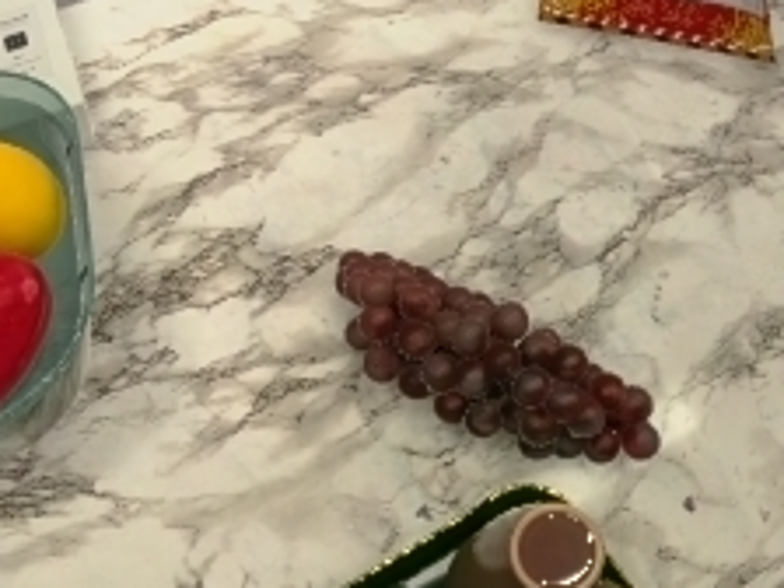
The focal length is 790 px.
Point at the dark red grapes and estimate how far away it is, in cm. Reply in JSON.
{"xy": [575, 404], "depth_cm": 38.1}
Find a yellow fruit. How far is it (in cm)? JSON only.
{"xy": [15, 180], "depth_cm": 40.3}
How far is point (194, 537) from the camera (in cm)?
38.6
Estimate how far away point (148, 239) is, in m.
0.496
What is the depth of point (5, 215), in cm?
39.8
